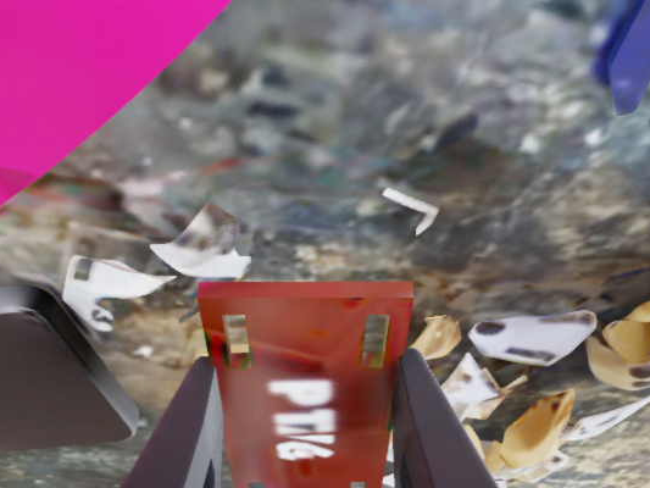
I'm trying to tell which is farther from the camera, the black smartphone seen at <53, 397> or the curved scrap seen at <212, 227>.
black smartphone
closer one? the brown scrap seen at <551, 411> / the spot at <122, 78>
spot at <122, 78>
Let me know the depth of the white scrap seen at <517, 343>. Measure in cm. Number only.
22.2
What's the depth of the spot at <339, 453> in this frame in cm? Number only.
14.7
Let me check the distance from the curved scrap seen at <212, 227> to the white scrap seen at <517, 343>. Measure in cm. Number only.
8.9
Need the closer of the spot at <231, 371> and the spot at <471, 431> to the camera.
spot at <231, 371>
